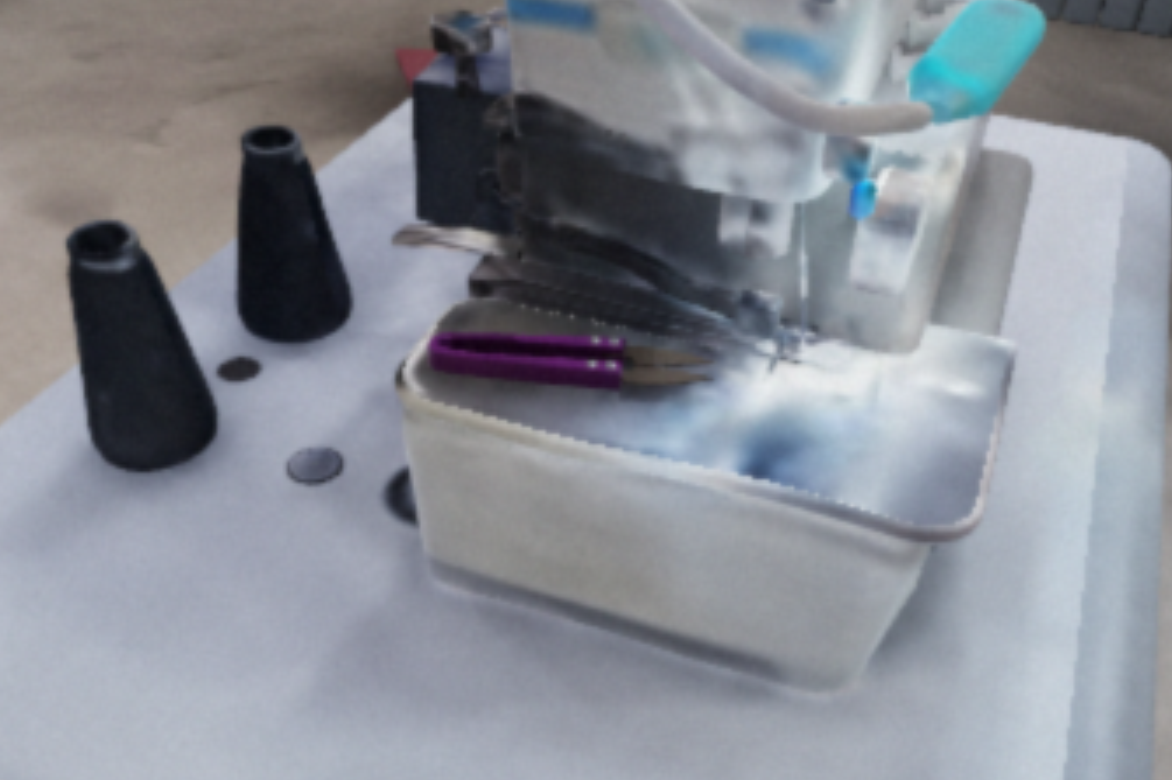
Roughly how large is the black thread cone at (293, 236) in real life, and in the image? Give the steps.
Actual size: about 10.9 cm
Opposite edges: (293, 129), (293, 342)
Size in the image = 342 - 129 = 213 px
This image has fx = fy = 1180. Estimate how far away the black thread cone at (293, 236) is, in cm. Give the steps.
Distance from the camera = focal length * actual size / size in the image = 1180 * 10.9 / 213 = 60.4 cm
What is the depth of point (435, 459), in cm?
43.8
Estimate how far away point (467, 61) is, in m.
0.416
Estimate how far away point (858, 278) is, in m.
0.398
